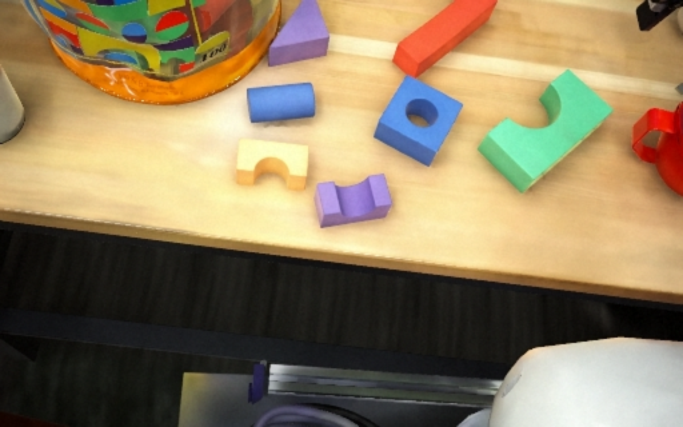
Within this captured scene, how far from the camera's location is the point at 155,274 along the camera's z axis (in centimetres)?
175.4

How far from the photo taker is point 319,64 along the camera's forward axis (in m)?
0.84

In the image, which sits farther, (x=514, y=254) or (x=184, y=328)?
(x=184, y=328)

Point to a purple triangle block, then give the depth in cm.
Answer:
(298, 42), 79.9 cm

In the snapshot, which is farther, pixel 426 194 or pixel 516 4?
pixel 516 4

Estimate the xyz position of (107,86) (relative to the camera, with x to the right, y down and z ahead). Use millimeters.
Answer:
(-267, -145, 775)

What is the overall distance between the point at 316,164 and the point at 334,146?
0.03 metres

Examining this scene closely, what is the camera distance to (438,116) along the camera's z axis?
0.78 metres

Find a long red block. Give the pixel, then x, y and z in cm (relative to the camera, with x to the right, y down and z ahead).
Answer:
(416, 52), at (9.0, -19.2, 81.5)

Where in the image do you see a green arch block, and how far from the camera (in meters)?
[511,156], 0.773 meters

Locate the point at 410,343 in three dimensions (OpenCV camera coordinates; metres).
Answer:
(0.180, 0.340, 1.783)

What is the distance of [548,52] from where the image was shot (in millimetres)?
889

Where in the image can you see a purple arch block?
[332,210]

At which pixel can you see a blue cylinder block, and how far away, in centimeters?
[276,110], 76.7 centimeters

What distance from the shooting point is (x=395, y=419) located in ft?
2.40

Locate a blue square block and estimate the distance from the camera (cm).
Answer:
[412, 144], 77.6 cm

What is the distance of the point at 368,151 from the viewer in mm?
796

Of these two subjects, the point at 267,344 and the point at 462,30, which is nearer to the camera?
the point at 462,30

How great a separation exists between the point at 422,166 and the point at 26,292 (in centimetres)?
127.4

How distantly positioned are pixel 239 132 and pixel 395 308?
43.97 inches

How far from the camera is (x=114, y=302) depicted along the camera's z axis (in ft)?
5.61

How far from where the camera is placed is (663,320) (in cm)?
191.6

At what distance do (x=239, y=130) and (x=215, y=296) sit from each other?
3.405 feet
